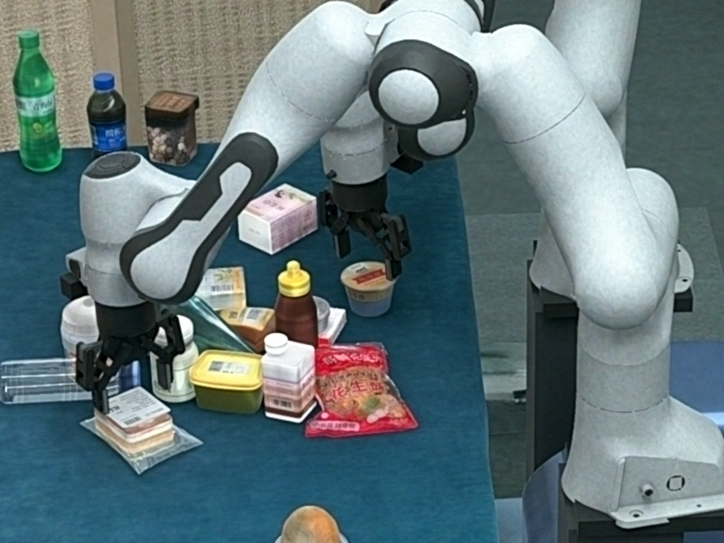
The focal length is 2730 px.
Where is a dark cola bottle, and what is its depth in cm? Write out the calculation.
Location: (114, 123)
Endpoints: (88, 126), (126, 121)
Span in pixels = sqrt((126 - 88)^2 + (126 - 121)^2) = 38 px
Physical span: about 5.6 cm
Depth = focal length * physical span / span in pixels = 2730 * 5.6 / 38 = 402.3 cm
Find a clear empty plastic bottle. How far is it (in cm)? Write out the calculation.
Location: (17, 389)
Endpoints: (42, 358), (44, 401)
Span in pixels = sqrt((44 - 42)^2 + (401 - 358)^2) = 43 px
Physical span: about 5.6 cm
Depth = focal length * physical span / span in pixels = 2730 * 5.6 / 43 = 355.5 cm
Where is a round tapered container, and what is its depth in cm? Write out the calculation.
Location: (376, 295)
Endpoints: (362, 261), (381, 313)
Span in pixels = sqrt((381 - 362)^2 + (313 - 261)^2) = 55 px
Physical span: about 8.0 cm
Depth = focal length * physical span / span in pixels = 2730 * 8.0 / 55 = 397.1 cm
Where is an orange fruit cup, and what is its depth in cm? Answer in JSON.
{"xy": [313, 528], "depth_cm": 322.8}
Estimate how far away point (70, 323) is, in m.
3.55
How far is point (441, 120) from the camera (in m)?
3.02
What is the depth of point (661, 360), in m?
3.21
